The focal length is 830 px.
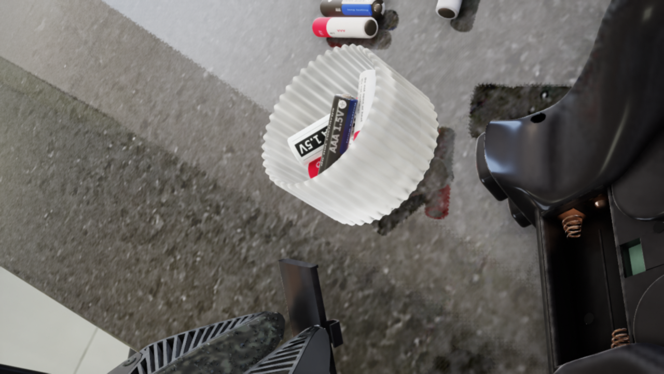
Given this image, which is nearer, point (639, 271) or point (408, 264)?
point (639, 271)

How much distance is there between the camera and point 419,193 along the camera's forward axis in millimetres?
342

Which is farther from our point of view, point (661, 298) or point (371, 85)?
point (371, 85)

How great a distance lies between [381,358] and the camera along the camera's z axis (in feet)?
1.038

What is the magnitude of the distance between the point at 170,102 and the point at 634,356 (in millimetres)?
400

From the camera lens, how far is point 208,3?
0.572 metres

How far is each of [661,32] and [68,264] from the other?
1.410 feet

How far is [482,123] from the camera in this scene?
334 mm

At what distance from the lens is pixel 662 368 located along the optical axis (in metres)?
0.190

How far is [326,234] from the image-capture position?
0.373m

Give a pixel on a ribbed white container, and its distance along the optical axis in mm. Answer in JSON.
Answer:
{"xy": [384, 176], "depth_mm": 334}

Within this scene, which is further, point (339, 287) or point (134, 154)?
point (134, 154)

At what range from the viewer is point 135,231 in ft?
1.643

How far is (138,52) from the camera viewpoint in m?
0.623

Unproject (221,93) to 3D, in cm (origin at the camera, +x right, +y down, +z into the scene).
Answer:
(-6.6, -5.6, 50.1)

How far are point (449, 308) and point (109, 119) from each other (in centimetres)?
37.5

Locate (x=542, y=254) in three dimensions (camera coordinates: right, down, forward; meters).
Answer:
(0.062, 0.020, 0.245)
